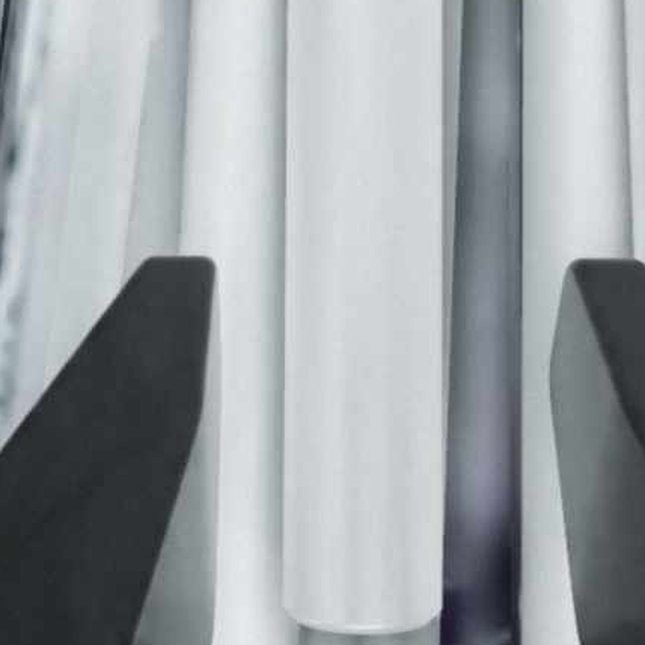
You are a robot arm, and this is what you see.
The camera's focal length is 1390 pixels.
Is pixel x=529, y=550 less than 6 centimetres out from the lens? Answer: no
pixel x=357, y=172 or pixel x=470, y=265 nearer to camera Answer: pixel x=357, y=172
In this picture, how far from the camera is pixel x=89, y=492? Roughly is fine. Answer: ~6 centimetres
